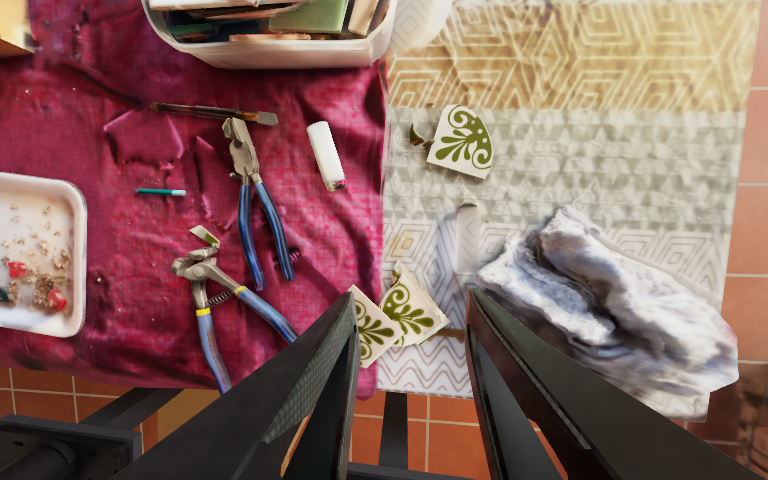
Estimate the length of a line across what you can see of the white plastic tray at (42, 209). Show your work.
True size ≈ 19.7 cm
Edge pixels: (43, 178), (43, 333)
Apparent size = 333 - 178 = 155 px
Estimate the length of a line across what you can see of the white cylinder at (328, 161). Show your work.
True size ≈ 7.8 cm
Edge pixels: (315, 123), (338, 189)
Apparent size = √((338 - 315)² + (189 - 123)²) = 70 px
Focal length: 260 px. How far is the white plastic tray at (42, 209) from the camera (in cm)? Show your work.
Depth = focal length × true size / apparent size = 260 × 19.7 / 155 = 33.0 cm
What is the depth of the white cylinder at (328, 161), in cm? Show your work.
Depth = focal length × true size / apparent size = 260 × 7.8 / 70 = 29.0 cm
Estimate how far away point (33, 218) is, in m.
0.341
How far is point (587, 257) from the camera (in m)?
0.259
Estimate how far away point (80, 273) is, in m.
0.326
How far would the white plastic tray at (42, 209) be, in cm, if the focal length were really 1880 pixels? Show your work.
Depth = focal length × true size / apparent size = 1880 × 19.7 / 155 = 238.9 cm
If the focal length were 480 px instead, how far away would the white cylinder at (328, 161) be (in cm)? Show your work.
Depth = focal length × true size / apparent size = 480 × 7.8 / 70 = 53.5 cm
